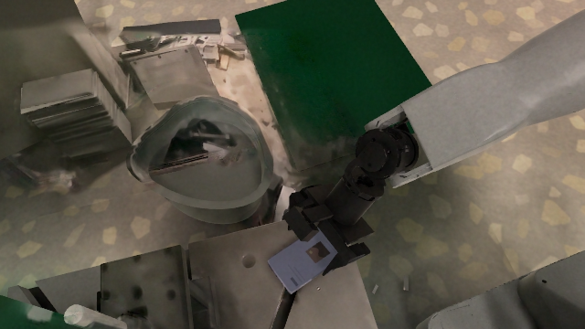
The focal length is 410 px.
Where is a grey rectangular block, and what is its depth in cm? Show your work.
Position in the image: (47, 93)
Opposite edges: (21, 96), (92, 80)
Apparent size = √((92 − 21)² + (96 − 80)²) = 73 px
Actual size ≈ 25.4 cm
Depth = focal length × actual size ÷ apparent size = 410 × 25.4 ÷ 73 = 142.7 cm
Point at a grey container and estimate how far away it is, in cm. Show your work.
Position in the image: (207, 185)
Opposite edges: (173, 205), (243, 107)
Apparent size = √((243 − 173)² + (205 − 107)²) = 120 px
Actual size ≈ 39.2 cm
Depth = focal length × actual size ÷ apparent size = 410 × 39.2 ÷ 120 = 133.9 cm
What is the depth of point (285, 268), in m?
0.68
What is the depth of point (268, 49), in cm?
197.8
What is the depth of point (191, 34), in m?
1.84
